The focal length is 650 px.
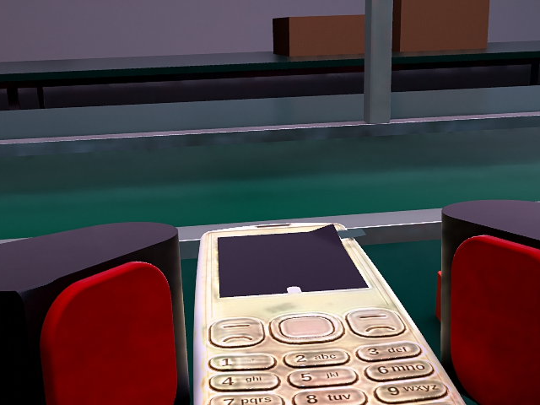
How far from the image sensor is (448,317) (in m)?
0.141

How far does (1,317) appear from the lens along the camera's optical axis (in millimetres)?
99

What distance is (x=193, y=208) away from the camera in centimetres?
52.0

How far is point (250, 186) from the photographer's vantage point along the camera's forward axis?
58.7cm

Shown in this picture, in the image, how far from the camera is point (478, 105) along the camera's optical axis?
1071mm

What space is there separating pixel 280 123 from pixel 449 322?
31.95 inches

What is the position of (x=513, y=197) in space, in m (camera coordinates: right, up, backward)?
(0.196, 0.004, -0.531)

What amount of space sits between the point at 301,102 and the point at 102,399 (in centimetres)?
110.7

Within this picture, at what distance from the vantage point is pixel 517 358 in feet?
0.392

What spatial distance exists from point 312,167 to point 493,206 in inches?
20.38

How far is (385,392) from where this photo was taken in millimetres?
127

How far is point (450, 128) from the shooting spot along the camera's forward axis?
852mm

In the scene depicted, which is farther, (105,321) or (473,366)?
(473,366)

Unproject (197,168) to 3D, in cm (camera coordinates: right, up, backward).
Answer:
(-7.5, 3.5, -67.2)

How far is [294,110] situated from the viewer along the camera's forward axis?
108.7 centimetres

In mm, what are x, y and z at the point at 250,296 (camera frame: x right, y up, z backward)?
(-5, -25, -176)

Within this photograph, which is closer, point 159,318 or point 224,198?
point 159,318

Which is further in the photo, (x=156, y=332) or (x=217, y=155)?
(x=217, y=155)

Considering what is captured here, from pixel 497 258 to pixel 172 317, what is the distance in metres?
0.062

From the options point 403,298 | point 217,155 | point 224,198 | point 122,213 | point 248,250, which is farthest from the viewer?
point 217,155

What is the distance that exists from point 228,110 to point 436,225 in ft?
2.386

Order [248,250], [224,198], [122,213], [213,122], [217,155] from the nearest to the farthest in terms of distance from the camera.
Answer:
1. [248,250]
2. [122,213]
3. [224,198]
4. [217,155]
5. [213,122]
